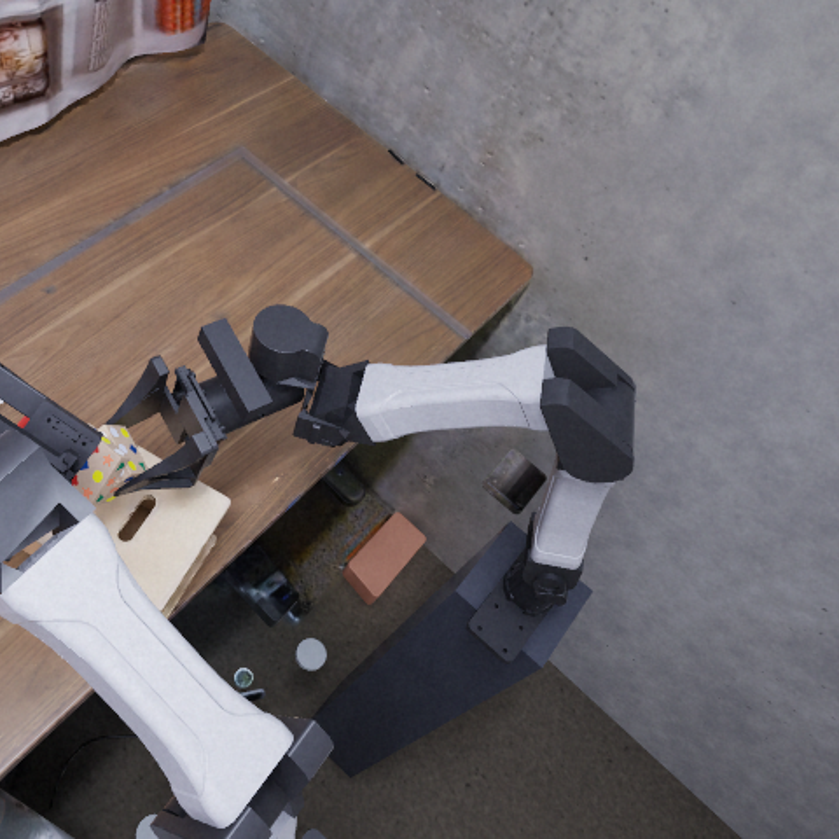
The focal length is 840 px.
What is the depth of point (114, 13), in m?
1.279
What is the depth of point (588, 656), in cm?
190.2
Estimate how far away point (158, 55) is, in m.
1.452
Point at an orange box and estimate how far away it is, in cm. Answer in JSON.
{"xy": [378, 575], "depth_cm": 194.5}
